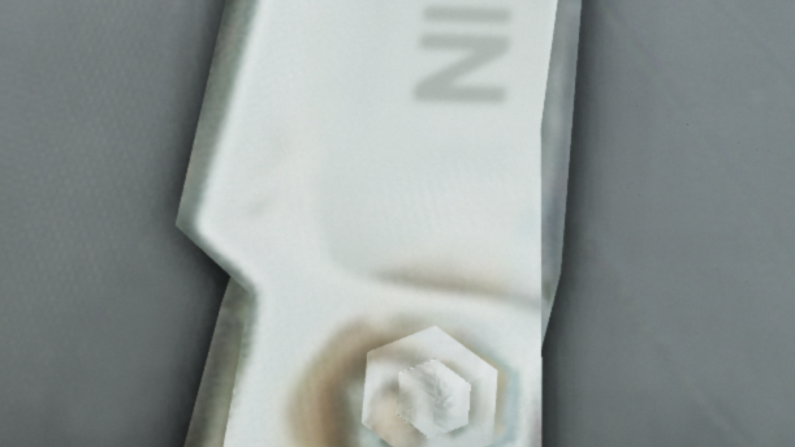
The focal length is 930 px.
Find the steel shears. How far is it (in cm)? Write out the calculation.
Position in the image: (375, 338)
Endpoints: (198, 123), (565, 205)
Size in the image = sqrt((565 - 198)**2 + (205 - 123)**2) = 376 px
True size ~ 3.8 cm
Depth = focal length * true size / size in the image = 930 * 3.8 / 376 = 9.4 cm
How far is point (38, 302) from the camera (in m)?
0.103
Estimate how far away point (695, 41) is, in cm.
11.0
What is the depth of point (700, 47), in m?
0.109
